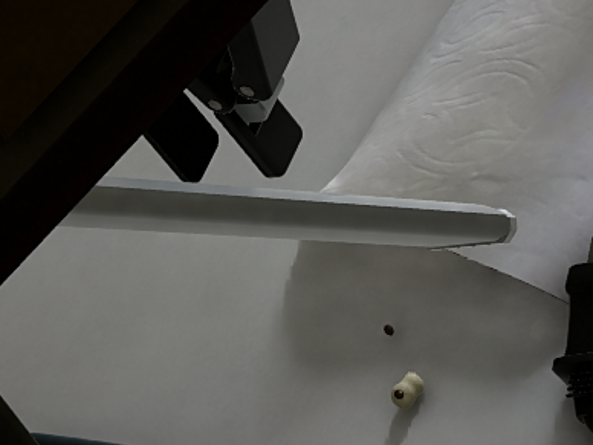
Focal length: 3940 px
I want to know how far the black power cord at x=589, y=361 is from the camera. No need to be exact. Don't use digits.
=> One hundred thirty-three centimetres
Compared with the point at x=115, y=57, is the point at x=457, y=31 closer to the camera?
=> No
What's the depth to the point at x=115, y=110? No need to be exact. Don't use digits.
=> Seventy-seven centimetres
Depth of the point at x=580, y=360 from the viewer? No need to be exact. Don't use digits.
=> One hundred thirty-three centimetres
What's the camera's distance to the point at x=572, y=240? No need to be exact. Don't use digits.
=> One hundred thirty-eight centimetres
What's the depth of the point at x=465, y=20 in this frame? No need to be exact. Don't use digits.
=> One hundred fifty centimetres
